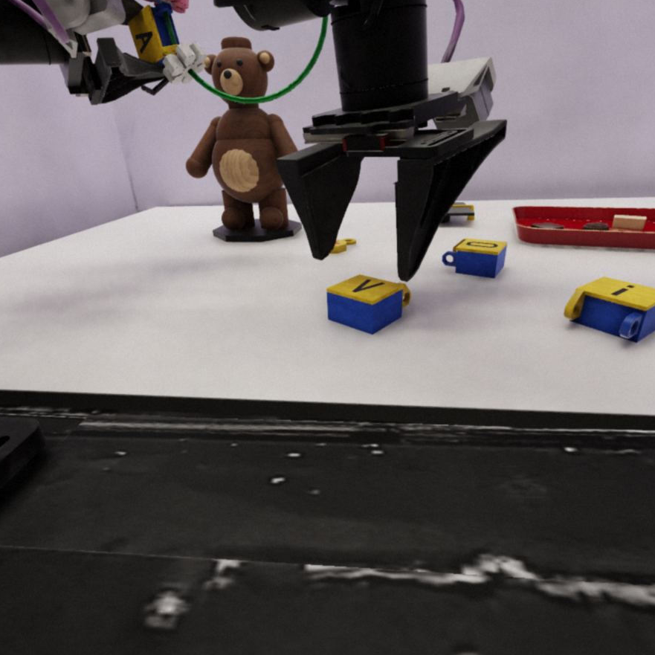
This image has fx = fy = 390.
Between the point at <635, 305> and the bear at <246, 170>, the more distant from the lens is the bear at <246, 170>.
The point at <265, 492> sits 161 millimetres from the camera.
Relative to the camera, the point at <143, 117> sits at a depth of 820 millimetres.
